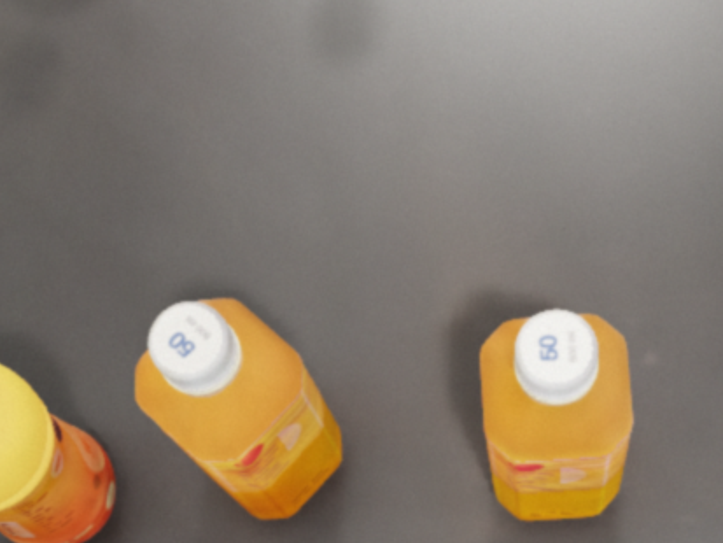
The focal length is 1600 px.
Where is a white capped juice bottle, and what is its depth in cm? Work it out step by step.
Position in the image: (270, 405)
Edge pixels: (192, 460), (299, 353)
Apparent size = √((299 - 192)² + (460 - 353)²) = 151 px
Real size ≈ 6.3 cm
Distance = focal length × real size / apparent size = 1600 × 6.3 / 151 = 66.8 cm
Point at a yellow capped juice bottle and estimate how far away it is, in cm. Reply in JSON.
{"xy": [34, 459], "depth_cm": 68.1}
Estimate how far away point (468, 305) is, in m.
0.836
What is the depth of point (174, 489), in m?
0.821
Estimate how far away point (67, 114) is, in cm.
87.6
